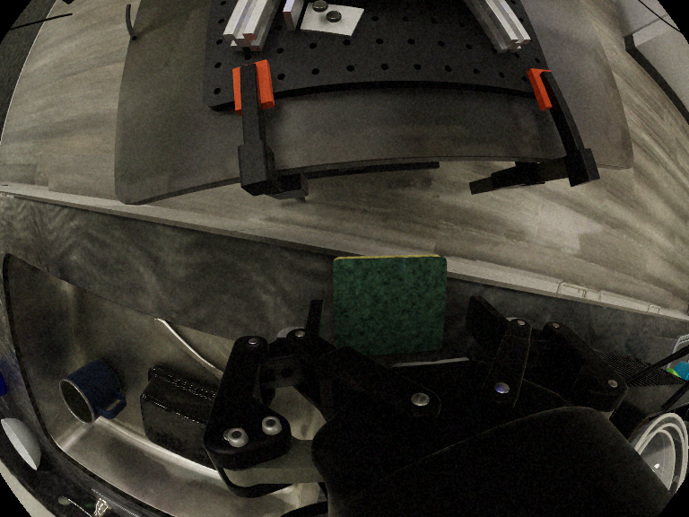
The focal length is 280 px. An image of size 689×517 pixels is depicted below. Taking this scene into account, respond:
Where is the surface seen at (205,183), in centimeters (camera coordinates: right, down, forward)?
(-10.7, -5.8, 19.2)

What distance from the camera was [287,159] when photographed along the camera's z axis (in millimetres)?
191

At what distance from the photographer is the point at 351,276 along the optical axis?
7.07 inches

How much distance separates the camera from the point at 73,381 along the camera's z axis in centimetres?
26.6

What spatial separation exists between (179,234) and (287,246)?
0.286ft

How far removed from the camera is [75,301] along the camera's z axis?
33.9 cm

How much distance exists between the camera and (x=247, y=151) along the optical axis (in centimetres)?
14.9

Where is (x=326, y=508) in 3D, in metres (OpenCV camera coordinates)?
(-0.007, 0.095, 0.076)

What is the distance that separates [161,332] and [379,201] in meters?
0.81

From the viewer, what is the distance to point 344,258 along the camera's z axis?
181 millimetres

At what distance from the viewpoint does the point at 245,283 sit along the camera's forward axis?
7.69 inches

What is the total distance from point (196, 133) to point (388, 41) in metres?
0.17

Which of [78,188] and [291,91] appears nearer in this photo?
[291,91]

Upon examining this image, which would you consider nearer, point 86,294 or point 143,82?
point 143,82

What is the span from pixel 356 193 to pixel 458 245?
1.422 feet

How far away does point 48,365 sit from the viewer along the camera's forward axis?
0.28 m

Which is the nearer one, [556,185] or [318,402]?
[318,402]
